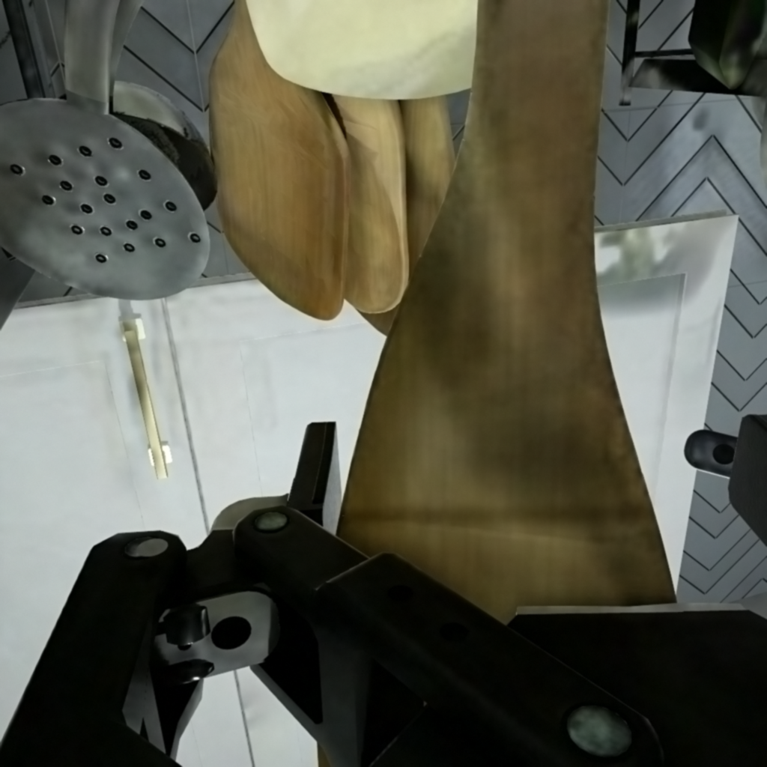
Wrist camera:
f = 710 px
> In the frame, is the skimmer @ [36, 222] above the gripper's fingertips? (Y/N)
Y.
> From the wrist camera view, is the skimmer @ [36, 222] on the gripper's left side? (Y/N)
Y.
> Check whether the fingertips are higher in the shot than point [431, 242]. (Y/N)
N.
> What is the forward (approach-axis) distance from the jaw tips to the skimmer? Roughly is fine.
11 cm.
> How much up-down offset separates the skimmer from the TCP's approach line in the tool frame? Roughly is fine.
3 cm up.
